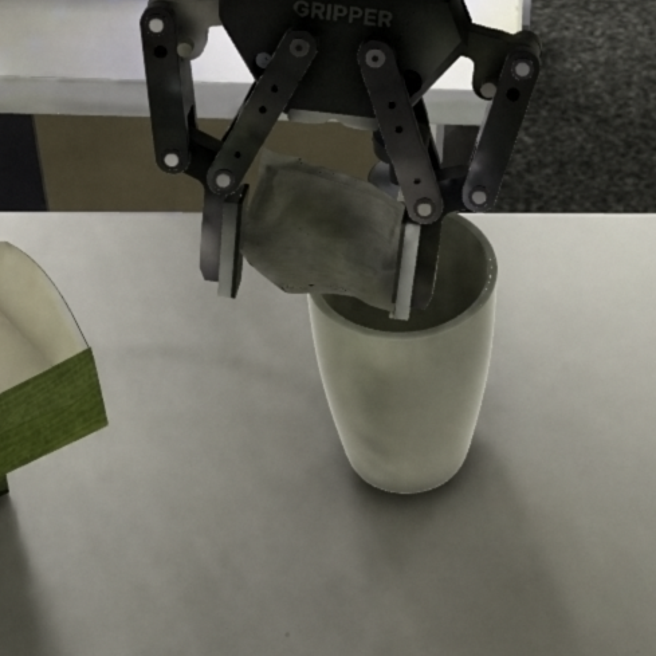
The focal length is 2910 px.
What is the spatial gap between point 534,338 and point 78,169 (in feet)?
2.162

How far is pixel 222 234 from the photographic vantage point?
1.003 m

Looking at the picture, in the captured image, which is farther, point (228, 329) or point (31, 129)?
point (31, 129)

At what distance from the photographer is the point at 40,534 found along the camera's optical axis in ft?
3.711

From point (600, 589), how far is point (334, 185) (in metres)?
0.187

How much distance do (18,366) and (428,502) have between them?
0.209m

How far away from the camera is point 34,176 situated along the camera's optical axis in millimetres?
1613

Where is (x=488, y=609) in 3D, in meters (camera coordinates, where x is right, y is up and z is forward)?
(0.061, -0.106, 1.097)

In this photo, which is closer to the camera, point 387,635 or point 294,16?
point 294,16

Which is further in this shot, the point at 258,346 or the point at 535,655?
the point at 258,346

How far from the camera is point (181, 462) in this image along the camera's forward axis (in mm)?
1153

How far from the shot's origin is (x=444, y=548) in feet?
3.669

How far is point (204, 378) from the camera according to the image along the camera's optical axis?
1183 mm

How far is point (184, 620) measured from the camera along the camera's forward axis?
110.0cm

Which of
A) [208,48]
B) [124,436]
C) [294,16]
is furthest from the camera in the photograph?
[208,48]

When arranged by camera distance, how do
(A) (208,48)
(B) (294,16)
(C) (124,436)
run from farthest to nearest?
1. (A) (208,48)
2. (C) (124,436)
3. (B) (294,16)

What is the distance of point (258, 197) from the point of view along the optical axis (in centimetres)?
104.6

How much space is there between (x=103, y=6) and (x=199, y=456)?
0.477 metres

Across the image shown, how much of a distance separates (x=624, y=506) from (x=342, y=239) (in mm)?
179

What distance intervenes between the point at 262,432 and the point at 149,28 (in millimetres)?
239

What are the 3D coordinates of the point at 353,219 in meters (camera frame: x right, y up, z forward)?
(0.009, 0.039, 1.039)

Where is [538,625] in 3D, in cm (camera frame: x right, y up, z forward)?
(7.9, -11.2, 109.1)

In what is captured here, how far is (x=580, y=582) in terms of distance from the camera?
3.622 feet
